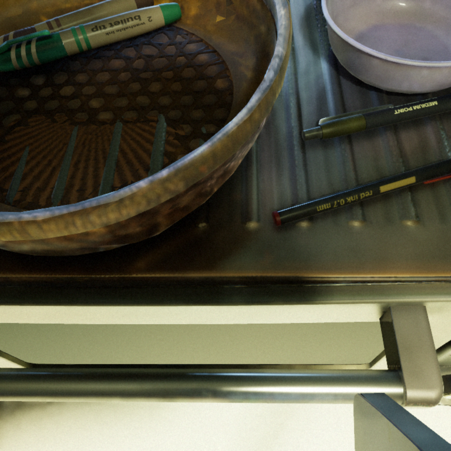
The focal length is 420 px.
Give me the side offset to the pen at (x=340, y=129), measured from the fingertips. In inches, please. 3.3 right
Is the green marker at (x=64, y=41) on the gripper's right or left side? left
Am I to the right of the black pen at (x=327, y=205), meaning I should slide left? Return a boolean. false
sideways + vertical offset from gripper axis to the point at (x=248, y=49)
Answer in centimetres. 3.0 right / 18.8 up
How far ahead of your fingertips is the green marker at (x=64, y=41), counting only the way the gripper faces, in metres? 0.166
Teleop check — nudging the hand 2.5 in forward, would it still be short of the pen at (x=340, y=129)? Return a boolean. true
